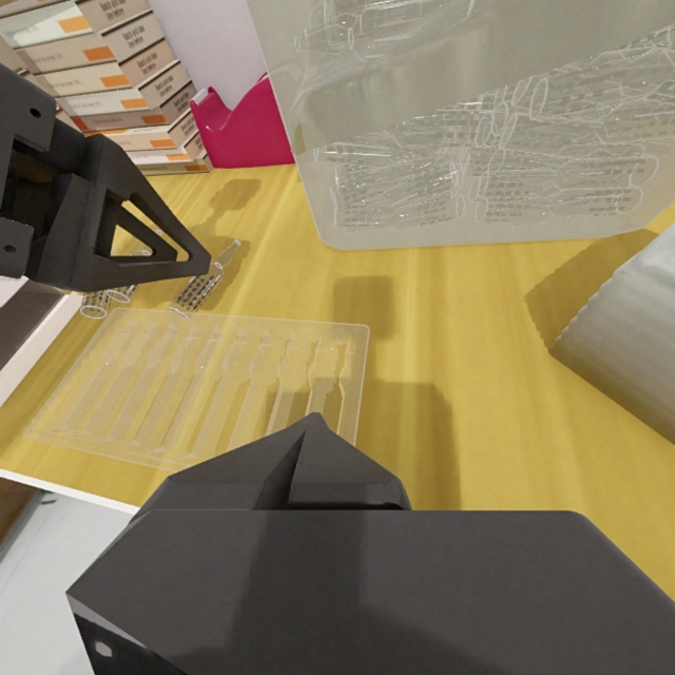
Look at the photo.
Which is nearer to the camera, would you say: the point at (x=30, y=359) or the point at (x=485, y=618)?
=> I'd say the point at (x=485, y=618).
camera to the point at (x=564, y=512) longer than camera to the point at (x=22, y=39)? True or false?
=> False
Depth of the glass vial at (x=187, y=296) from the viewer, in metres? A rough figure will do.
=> About 0.19m from the camera.
